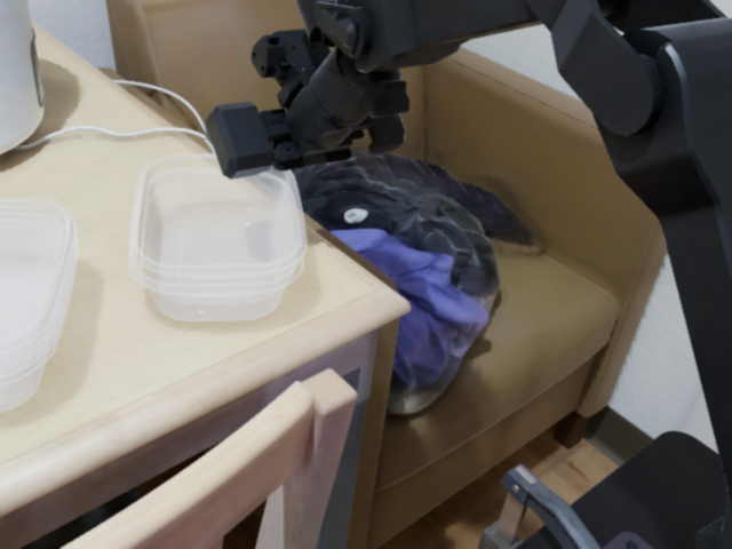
Q: Please tell me the depth of the clear lunchbox at pixel (181, 304) as seen from the camera.
A: approx. 66.3 centimetres
Q: Please tell me the depth of pixel (532, 150) as seen from the camera.
A: approx. 143.9 centimetres
Q: Please tell me the depth of pixel (54, 453) as seen from the camera.
A: approx. 56.2 centimetres
